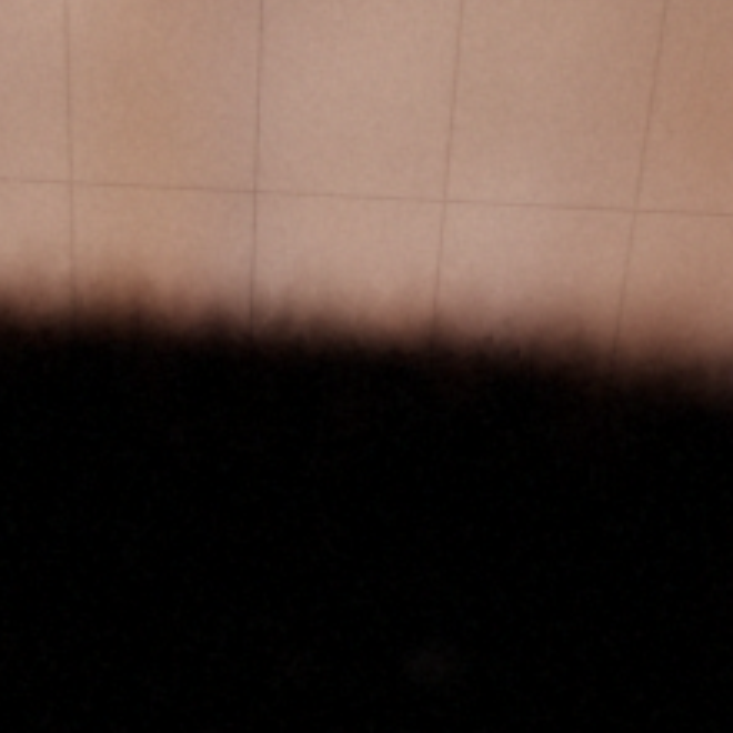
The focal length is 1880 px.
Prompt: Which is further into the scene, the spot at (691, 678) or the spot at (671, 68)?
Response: spot at (691, 678)

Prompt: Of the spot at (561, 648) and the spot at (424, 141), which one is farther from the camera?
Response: spot at (561, 648)

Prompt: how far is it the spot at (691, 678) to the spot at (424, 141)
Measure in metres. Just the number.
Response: 0.97

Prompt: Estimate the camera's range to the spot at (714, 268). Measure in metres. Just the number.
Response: 2.59

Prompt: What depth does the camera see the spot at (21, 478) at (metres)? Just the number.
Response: 2.77

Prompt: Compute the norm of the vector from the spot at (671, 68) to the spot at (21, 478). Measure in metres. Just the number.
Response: 1.09

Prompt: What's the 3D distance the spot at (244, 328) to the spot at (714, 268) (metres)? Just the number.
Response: 0.64

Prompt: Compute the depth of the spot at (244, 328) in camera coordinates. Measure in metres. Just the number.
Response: 2.64

